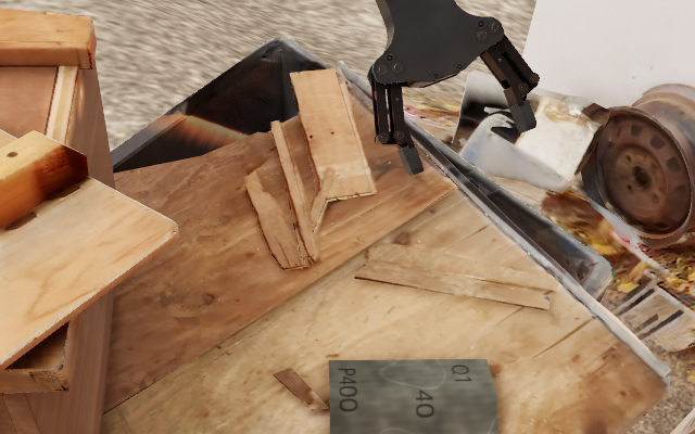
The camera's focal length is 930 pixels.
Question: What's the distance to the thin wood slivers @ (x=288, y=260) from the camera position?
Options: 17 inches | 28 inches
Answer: 28 inches

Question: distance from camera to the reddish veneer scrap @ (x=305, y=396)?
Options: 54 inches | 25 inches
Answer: 25 inches

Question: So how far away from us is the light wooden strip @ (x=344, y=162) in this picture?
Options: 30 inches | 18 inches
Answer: 30 inches

